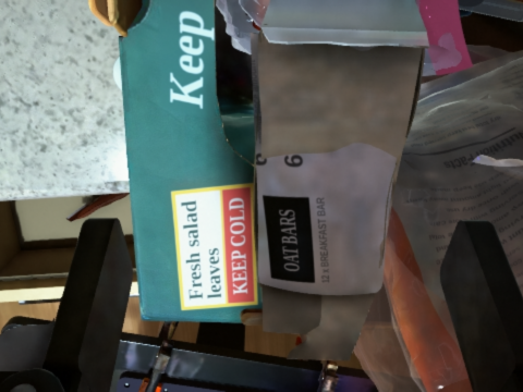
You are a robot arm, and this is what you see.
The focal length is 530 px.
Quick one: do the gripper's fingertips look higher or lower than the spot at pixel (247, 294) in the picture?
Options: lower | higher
higher
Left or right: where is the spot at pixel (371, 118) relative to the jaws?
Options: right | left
right
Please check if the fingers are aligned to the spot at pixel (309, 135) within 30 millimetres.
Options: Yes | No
Yes
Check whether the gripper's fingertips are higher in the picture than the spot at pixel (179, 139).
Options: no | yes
no
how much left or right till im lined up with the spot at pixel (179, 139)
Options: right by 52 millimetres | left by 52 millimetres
left by 52 millimetres
